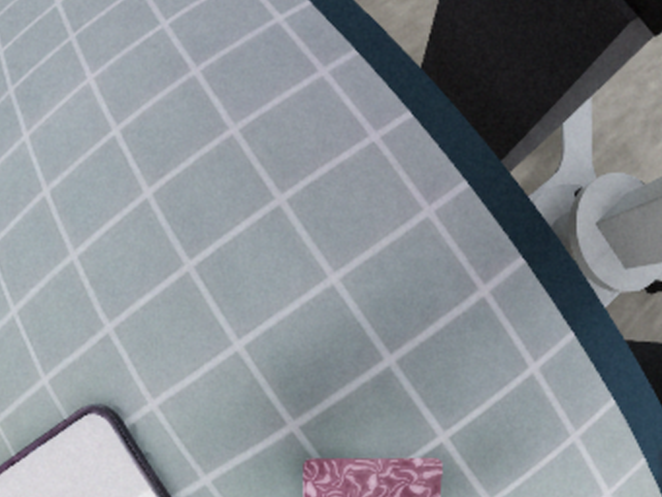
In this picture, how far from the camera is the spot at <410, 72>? 185 millimetres.
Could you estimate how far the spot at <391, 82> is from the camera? 185 millimetres.
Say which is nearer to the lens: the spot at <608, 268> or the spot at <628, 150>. The spot at <608, 268>.
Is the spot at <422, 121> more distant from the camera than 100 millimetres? Yep.
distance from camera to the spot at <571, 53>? 249 millimetres.
